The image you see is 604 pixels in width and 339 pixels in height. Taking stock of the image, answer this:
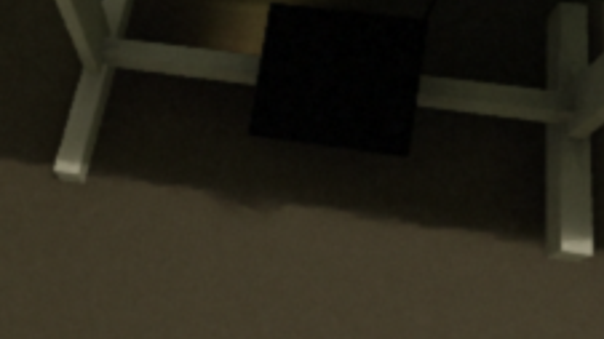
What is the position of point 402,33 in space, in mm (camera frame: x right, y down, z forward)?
(163, -237, 1099)

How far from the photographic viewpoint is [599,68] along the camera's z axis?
107.9 centimetres

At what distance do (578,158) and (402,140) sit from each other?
303 mm

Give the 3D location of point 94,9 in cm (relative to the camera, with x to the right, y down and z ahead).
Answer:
(-37.4, -29.0, 100.7)

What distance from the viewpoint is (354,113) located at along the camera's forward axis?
1.068 m

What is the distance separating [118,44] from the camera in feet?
3.565

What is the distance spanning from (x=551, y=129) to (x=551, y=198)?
13.6cm

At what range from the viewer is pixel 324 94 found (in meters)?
1.070

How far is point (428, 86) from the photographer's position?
3.664ft

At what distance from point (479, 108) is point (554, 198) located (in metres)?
0.200

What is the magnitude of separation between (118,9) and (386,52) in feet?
1.742

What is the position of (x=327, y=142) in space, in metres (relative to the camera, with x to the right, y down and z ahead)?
(0.036, -0.046, 1.056)

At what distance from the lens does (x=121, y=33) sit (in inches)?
45.77

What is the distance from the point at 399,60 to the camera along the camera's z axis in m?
1.091

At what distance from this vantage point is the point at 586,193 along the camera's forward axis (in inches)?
43.26

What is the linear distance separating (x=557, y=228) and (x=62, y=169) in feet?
2.829

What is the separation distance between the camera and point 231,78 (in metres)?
1.114
